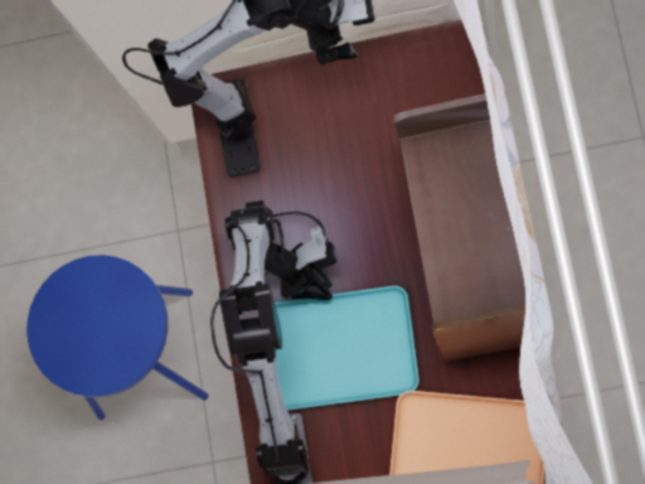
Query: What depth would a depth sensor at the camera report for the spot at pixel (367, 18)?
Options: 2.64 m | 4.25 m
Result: 2.64 m
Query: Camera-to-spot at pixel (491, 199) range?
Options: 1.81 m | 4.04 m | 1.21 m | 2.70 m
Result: 2.70 m
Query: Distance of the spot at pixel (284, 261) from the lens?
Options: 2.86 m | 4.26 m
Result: 2.86 m
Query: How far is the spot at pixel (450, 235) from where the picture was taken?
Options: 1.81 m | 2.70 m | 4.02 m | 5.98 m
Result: 2.70 m
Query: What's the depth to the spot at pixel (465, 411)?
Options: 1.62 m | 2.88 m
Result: 2.88 m
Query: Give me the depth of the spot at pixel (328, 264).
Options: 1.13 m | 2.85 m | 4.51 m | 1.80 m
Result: 2.85 m
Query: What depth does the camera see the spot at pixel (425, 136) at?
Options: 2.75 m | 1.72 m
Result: 2.75 m
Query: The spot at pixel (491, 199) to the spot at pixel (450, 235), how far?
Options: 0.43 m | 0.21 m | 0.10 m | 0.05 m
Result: 0.10 m
